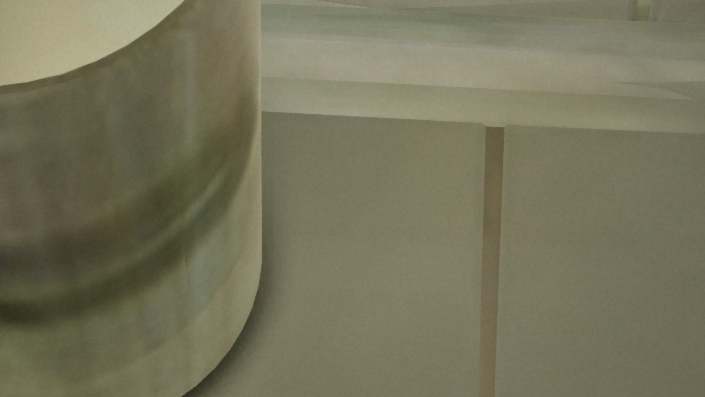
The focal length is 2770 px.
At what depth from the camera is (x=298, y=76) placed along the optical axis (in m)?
0.490

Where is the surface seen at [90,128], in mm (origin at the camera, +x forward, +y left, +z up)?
(354, 34, 9)

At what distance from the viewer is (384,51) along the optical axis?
1.610 ft

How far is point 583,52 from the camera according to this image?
490mm

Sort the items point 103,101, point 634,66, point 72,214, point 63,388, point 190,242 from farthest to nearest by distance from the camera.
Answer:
point 634,66 → point 63,388 → point 190,242 → point 72,214 → point 103,101

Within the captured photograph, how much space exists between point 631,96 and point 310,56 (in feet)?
0.188

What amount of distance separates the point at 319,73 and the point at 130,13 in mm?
47

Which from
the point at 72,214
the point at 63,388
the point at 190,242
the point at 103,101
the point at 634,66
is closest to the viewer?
the point at 103,101

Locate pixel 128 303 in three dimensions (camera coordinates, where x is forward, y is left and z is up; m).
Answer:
(0.413, 0.033, -0.016)

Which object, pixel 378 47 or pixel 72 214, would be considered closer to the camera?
pixel 72 214

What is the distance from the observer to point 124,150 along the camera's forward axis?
14.35 inches

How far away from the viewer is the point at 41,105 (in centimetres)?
34.3

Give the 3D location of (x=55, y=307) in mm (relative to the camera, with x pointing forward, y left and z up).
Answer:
(406, 44, -16)

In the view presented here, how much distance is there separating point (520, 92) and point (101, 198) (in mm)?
133

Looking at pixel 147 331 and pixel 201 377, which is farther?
pixel 201 377

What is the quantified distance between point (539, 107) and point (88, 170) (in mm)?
142

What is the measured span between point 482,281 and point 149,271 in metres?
0.087

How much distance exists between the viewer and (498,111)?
0.489 m

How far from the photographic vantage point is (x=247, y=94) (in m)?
0.393

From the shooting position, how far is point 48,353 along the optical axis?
0.424m

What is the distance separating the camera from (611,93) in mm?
490

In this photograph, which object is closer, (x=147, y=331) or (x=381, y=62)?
(x=147, y=331)
